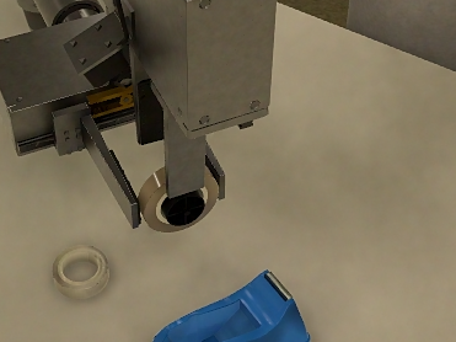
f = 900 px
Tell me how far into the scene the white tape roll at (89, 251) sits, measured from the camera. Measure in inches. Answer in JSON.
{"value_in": 26.5}
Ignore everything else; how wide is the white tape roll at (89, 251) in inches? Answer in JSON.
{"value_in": 1.6}
